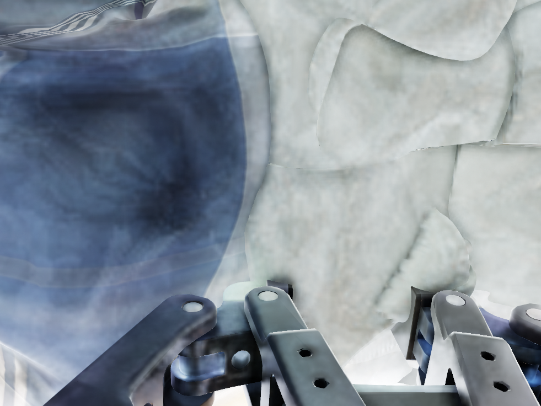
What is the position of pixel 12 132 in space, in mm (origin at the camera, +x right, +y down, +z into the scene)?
(-51, -14, 98)

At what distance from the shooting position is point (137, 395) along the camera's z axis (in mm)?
92

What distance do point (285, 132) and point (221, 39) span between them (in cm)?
2.8

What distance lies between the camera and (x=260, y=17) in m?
0.122

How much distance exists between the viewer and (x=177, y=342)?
0.106m

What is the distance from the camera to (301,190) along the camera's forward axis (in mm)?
129

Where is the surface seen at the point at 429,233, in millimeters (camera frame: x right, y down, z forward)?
(46, 9, 144)

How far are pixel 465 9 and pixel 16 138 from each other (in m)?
0.100

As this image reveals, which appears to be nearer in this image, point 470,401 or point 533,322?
point 470,401

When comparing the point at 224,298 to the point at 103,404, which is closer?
the point at 103,404

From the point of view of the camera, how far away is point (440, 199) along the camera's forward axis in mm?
151

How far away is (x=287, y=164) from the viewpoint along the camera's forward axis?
0.432 ft

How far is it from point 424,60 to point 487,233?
61mm

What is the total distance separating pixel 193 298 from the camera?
0.121 m

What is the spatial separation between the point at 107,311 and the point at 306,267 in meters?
0.054

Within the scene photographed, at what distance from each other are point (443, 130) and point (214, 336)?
79 millimetres

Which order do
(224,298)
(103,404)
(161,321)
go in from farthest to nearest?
(224,298), (161,321), (103,404)

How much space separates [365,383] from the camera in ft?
0.659

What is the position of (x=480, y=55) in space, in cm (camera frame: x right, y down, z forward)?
(5.2, -3.6, 12.3)

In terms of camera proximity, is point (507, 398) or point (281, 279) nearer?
point (507, 398)

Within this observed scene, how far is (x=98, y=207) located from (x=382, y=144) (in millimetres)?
71

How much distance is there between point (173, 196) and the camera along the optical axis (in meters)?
0.115

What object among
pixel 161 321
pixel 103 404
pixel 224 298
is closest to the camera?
pixel 103 404
